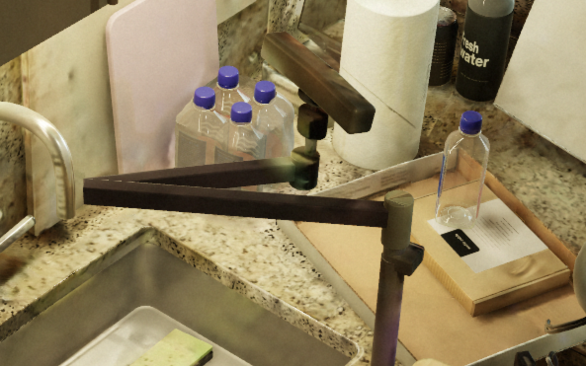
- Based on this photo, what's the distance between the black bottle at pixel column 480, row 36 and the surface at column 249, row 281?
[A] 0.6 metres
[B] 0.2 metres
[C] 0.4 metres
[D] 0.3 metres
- [A]
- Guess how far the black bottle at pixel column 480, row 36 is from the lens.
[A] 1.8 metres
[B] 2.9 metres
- [B]
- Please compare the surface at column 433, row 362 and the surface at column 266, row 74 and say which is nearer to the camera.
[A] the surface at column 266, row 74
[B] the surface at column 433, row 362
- [B]
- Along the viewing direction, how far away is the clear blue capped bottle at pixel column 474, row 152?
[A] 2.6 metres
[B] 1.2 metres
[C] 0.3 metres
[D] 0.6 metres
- [A]
